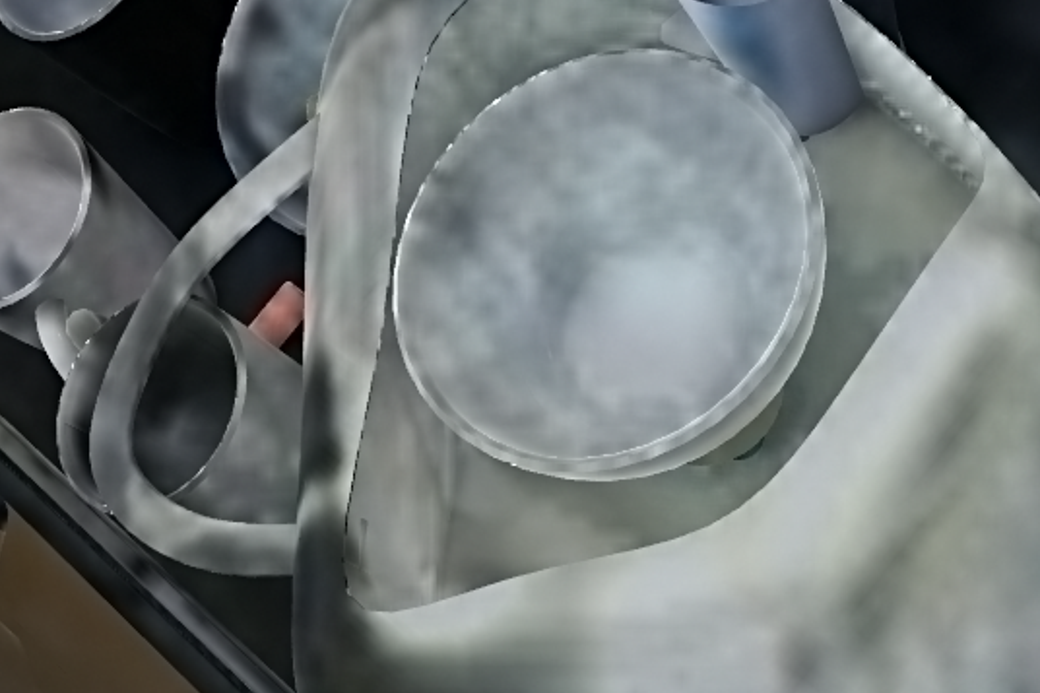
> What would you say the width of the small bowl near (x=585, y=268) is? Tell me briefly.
Somewhere near 122 mm.
